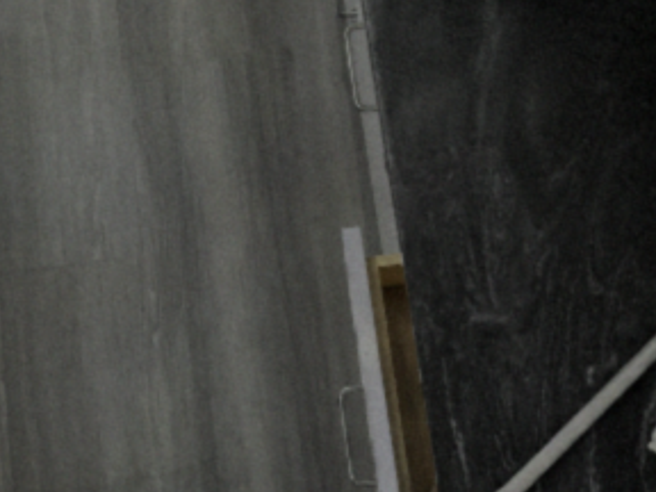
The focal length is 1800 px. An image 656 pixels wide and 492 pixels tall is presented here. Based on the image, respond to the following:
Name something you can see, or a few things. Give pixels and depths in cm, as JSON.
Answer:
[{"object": "white wrapped straw", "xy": [529, 472], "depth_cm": 173.9}]

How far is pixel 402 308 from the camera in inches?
77.15

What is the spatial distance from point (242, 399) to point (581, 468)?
985mm

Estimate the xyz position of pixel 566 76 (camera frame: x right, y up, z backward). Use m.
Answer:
(0.246, 0.176, -1.868)

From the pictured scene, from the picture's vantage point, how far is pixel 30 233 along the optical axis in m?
2.749

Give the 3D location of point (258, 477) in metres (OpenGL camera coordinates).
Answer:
(-0.102, -0.337, -2.629)

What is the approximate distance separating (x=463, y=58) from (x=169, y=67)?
40.31 inches

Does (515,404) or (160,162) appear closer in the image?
(515,404)

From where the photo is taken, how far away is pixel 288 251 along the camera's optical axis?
2726 mm

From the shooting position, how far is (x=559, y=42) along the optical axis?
6.165 ft

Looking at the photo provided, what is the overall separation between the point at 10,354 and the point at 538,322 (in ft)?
3.730

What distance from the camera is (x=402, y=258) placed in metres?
1.835

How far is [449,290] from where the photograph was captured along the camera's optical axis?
1.806 metres

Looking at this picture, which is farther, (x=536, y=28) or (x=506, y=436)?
(x=536, y=28)

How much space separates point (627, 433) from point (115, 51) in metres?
1.336

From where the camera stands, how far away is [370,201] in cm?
274.4

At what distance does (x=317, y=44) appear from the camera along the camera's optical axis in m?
2.822
